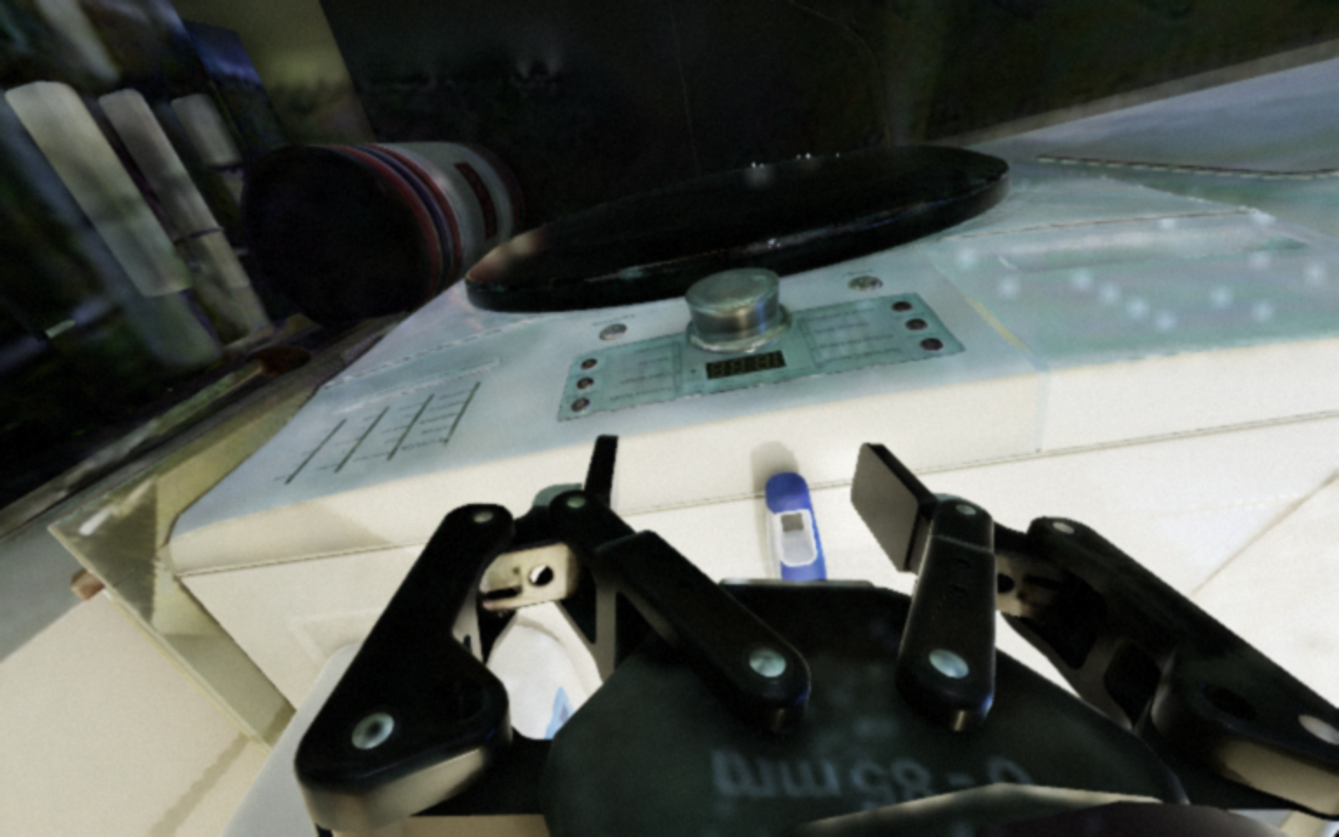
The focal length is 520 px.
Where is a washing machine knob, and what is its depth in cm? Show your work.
Pixel: (754, 304)
Edges: (686, 305), (779, 305)
Span in pixels = 779 - 686 = 93 px
Real span ≈ 4.9 cm
Distance from the camera = focal length · real span / span in pixels = 520 · 4.9 / 93 = 27.4 cm
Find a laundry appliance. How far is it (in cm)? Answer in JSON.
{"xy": [1306, 131], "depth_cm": 53.8}
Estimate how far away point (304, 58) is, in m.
1.042
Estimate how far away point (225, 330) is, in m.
0.761
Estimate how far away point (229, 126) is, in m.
0.821
